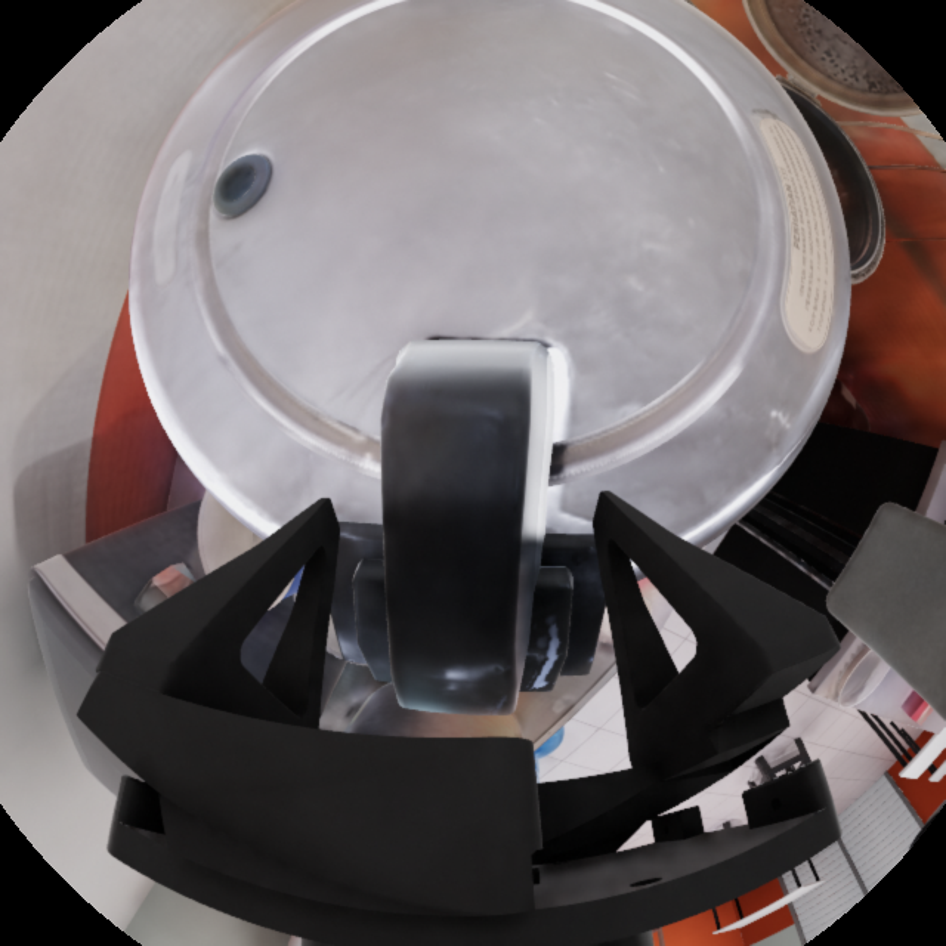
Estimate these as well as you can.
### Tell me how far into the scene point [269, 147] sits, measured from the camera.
11.5 centimetres

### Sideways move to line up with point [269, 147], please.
8.3 centimetres to the left

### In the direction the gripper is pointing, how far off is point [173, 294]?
7.2 centimetres

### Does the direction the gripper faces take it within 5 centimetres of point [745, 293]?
no

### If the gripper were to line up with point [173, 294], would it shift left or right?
left

